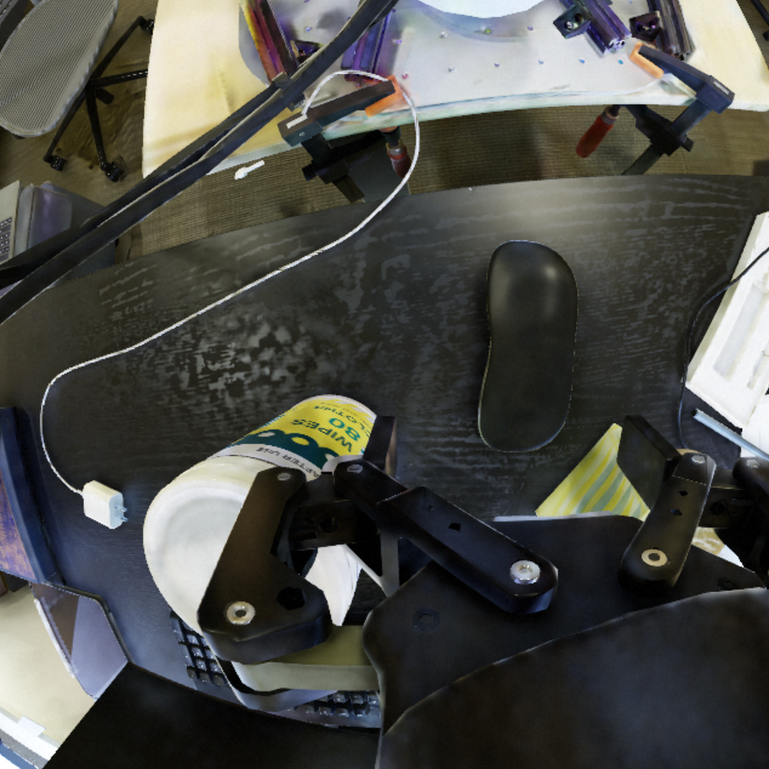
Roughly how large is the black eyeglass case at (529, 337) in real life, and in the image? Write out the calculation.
Actual size ≈ 16.4 cm
Edges: (522, 452), (535, 242)
Size in pixels = √((535 − 522)² + (452 − 242)²) = 210 px
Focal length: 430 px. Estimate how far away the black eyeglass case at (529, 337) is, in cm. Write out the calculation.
Depth = focal length × actual size / size in pixels = 430 × 16.4 / 210 = 33.6 cm
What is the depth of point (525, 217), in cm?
36.0
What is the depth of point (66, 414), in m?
0.365
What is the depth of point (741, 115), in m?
1.063
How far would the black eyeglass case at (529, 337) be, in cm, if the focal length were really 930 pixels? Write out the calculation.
Depth = focal length × actual size / size in pixels = 930 × 16.4 / 210 = 72.6 cm
